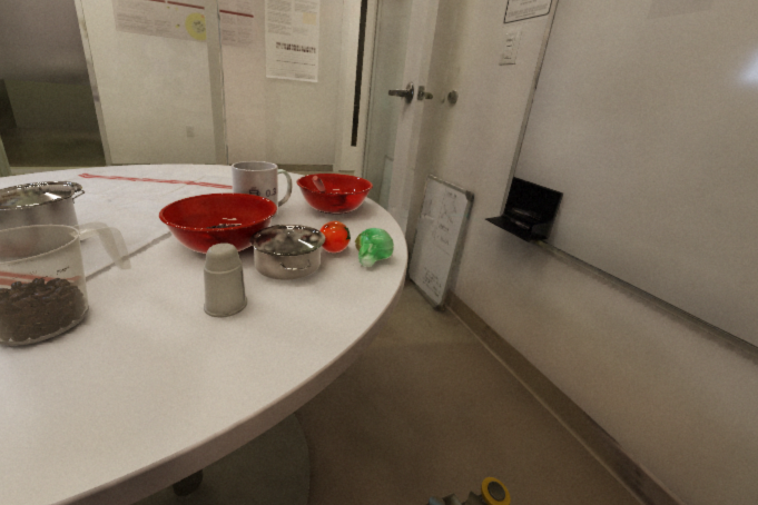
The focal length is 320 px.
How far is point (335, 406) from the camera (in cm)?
104.9
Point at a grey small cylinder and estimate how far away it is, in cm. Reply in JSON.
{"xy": [216, 271], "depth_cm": 32.4}
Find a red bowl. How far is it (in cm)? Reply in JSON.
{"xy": [183, 220], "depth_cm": 49.4}
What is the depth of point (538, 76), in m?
1.057
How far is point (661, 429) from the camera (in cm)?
81.3
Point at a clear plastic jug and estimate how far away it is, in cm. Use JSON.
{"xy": [35, 305], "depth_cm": 27.3}
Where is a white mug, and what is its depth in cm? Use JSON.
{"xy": [252, 176], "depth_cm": 55.4}
